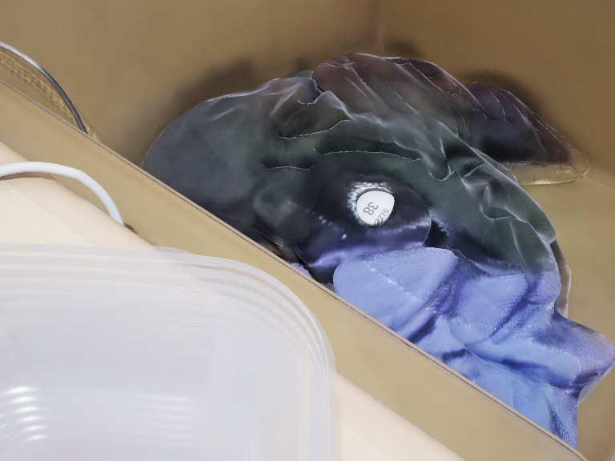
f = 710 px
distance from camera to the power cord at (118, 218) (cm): 39.5
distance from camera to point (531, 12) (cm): 89.0
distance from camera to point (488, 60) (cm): 96.8
